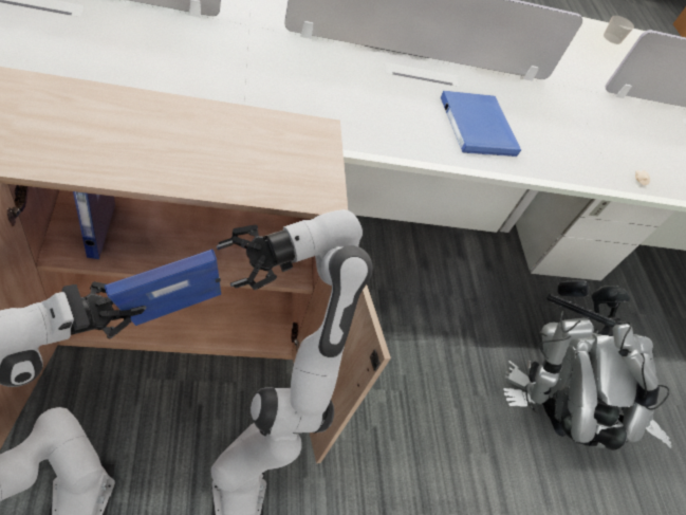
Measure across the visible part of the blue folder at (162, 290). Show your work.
Physical span ~ 23.2 cm
Edge pixels: (116, 306), (218, 272)
Apparent span = sqrt((218 - 116)**2 + (306 - 272)**2) = 108 px
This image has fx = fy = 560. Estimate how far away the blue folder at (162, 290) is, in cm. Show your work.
Distance = focal length * physical span / apparent span = 560 * 23.2 / 108 = 120.3 cm
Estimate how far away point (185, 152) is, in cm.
154.5
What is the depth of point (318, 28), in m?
2.23
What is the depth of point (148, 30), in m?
2.04
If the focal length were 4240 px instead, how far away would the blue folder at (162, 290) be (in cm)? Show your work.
Distance = focal length * physical span / apparent span = 4240 * 23.2 / 108 = 910.8 cm
